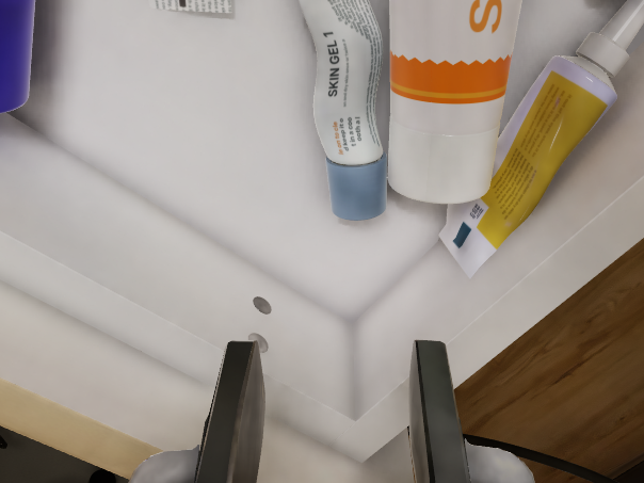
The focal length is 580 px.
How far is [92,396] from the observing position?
163 mm

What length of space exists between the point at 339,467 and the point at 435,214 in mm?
99

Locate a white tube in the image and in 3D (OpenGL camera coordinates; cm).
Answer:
(347,37), at (0.7, 6.0, -17.3)

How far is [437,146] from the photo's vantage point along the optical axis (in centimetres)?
16.7

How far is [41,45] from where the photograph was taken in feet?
0.622

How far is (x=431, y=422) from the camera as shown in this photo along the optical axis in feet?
0.350

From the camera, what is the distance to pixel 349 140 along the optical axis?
0.603 ft

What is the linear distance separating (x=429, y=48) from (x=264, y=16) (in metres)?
0.057

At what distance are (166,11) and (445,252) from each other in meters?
0.124

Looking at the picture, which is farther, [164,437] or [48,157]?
[48,157]

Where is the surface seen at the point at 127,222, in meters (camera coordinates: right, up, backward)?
(-0.066, 0.006, -0.201)

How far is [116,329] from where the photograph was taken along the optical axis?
0.594 ft

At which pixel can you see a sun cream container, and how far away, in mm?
[446,87], 159 mm

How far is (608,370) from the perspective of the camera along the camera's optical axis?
1.202 meters

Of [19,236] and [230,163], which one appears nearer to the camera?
[19,236]

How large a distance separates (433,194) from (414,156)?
13mm

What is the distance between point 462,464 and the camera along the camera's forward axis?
0.099m

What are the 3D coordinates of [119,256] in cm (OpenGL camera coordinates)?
(-6.4, -0.5, -18.6)

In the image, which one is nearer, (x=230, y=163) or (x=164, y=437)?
(x=164, y=437)
